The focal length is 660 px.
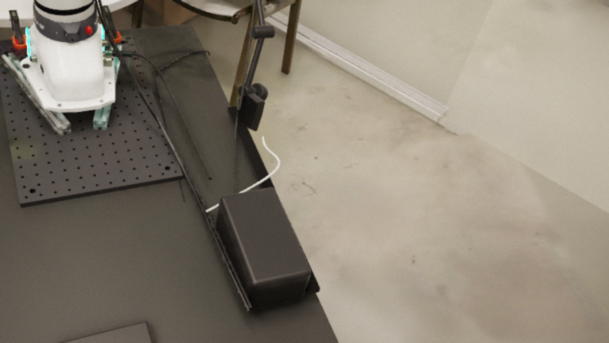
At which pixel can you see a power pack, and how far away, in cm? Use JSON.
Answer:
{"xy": [276, 247], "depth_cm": 115.3}

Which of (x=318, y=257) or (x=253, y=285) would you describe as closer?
(x=253, y=285)

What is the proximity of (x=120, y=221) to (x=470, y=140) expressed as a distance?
1856 millimetres

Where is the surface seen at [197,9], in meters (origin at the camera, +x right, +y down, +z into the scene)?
(-0.374, -0.566, 2.320)

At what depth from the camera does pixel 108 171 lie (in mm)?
1294

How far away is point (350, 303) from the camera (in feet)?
6.86

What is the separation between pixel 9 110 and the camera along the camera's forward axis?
1350 millimetres

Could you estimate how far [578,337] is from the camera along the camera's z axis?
216.4cm

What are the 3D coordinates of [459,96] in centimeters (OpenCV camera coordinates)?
(69.2, -33.5, 295.4)

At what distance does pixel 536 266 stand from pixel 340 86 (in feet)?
3.58

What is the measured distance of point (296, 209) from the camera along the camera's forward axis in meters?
2.32

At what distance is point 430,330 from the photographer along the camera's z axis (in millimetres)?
2076

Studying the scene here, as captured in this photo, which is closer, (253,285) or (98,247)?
(253,285)

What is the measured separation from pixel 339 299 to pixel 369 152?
708mm

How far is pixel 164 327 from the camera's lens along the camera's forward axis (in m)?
1.11

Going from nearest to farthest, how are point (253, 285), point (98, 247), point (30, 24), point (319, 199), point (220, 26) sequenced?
point (253, 285)
point (98, 247)
point (30, 24)
point (319, 199)
point (220, 26)

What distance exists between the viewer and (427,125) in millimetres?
2769

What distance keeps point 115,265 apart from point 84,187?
0.18m
